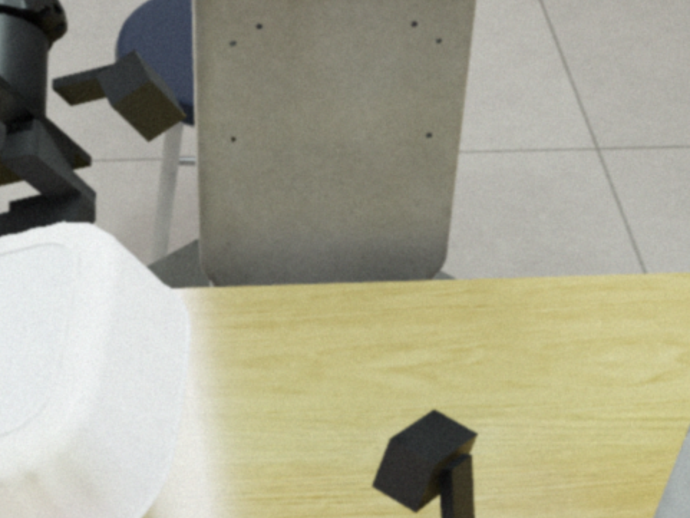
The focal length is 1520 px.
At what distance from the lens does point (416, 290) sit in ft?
3.521

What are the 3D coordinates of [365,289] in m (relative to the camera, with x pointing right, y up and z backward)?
(0.014, -0.021, -1.072)

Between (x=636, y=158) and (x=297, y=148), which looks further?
(x=636, y=158)

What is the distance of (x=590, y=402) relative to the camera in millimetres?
994

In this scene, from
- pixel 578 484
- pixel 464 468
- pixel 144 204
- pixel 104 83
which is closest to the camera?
pixel 464 468

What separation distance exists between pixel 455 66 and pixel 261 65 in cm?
13.0

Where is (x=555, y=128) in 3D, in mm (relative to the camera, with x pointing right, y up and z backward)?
(355, 220, -2565)

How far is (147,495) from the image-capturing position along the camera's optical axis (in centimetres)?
68.2

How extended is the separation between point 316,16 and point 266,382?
9.48 inches

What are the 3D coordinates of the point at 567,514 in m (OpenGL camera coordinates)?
(0.135, -0.155, -0.919)

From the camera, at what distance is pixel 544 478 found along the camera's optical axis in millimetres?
940

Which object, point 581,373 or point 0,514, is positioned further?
point 581,373

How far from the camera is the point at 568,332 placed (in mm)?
1046

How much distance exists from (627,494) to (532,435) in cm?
7.2

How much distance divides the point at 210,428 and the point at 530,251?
4.594 ft

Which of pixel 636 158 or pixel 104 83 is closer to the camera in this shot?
pixel 104 83

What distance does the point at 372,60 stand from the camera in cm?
101.3

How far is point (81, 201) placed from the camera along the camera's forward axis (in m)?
0.823

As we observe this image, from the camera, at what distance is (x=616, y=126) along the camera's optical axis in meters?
2.576

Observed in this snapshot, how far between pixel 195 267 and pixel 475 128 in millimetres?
1099

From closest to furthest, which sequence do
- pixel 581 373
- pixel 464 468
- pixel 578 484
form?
1. pixel 464 468
2. pixel 578 484
3. pixel 581 373

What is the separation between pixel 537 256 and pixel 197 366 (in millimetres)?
1355

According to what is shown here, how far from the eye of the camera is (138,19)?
1883 mm
